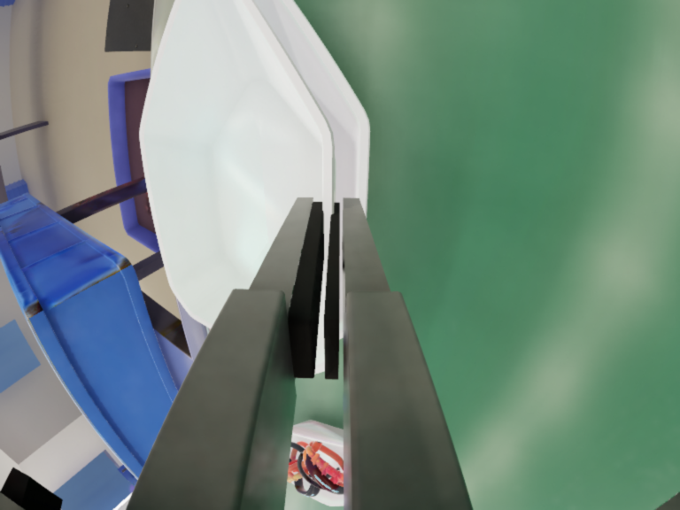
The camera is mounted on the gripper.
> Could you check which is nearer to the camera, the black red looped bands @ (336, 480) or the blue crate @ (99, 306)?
the black red looped bands
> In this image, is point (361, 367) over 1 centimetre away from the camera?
yes
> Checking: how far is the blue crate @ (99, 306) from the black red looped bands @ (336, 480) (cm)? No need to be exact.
24 centimetres
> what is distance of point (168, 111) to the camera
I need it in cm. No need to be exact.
10 centimetres
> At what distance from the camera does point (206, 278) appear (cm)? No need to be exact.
13 centimetres
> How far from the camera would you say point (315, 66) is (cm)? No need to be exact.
9 centimetres
